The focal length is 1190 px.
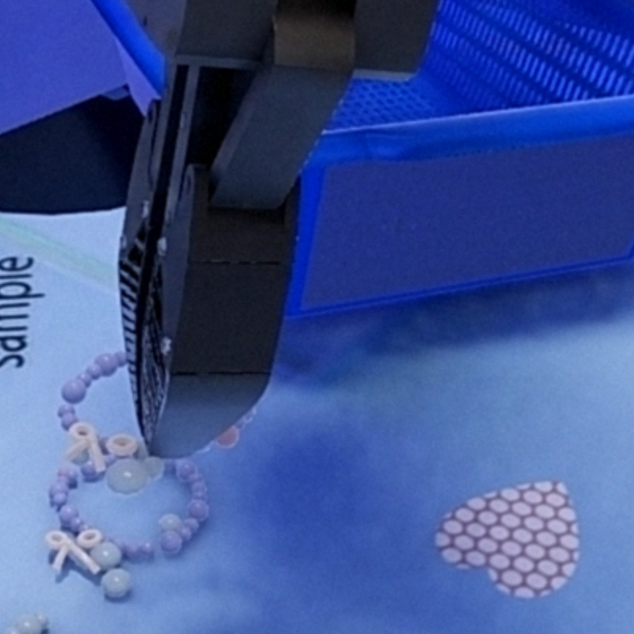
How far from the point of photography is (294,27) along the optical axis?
23.6 centimetres

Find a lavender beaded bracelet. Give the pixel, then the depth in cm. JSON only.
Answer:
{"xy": [125, 470], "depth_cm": 32.0}

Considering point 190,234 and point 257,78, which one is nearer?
point 257,78

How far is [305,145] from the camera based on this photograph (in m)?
0.26

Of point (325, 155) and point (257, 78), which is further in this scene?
point (325, 155)

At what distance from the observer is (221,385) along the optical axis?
0.960 feet

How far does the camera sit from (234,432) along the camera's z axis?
0.34 metres

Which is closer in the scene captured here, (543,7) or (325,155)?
(325,155)

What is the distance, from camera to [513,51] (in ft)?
2.31

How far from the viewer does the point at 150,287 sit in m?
0.30

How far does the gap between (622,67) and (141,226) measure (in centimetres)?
38.3

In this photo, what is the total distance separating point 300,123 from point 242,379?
72mm

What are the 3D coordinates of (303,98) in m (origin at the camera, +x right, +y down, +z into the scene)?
(-0.003, -0.045, 0.243)

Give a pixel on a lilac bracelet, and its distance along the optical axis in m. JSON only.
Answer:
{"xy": [106, 548], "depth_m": 0.414}

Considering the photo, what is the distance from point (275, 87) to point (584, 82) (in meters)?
0.44

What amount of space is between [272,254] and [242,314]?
16 mm

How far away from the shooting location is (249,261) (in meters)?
0.28

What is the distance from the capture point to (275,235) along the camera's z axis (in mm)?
279

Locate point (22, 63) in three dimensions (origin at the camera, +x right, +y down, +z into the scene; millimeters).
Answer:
(-185, -159, 734)
